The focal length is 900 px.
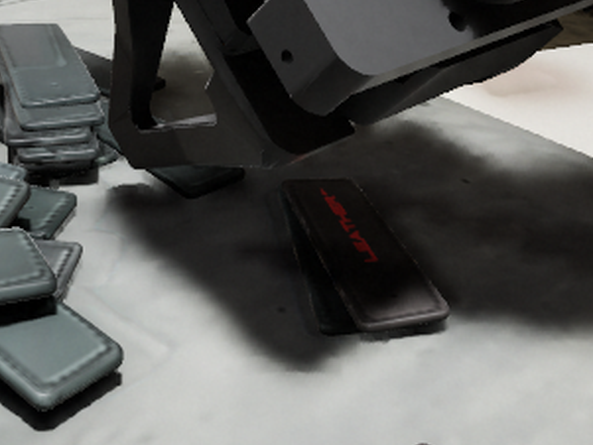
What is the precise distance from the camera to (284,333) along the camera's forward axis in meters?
0.198

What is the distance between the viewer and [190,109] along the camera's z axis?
0.971 ft

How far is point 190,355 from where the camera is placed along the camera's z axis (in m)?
0.190

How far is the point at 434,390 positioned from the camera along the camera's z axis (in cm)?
18.6

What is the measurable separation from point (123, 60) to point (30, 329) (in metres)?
0.066

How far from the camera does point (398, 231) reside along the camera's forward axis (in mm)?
239

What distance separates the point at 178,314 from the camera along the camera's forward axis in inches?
7.94

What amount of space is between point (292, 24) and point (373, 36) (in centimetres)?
1.3

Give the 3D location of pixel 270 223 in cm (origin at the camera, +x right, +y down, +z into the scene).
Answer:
(-0.7, 0.0, 23.8)

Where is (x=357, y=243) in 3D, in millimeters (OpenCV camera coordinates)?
(15, 5, 221)

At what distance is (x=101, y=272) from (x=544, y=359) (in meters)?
0.103

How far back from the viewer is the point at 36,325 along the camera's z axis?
177 mm

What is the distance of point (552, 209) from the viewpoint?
0.839ft

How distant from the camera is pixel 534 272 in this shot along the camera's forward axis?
227 mm

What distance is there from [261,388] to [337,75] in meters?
0.075

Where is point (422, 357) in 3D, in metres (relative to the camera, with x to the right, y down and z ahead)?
(0.027, 0.029, 0.195)

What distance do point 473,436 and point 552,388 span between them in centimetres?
2.4
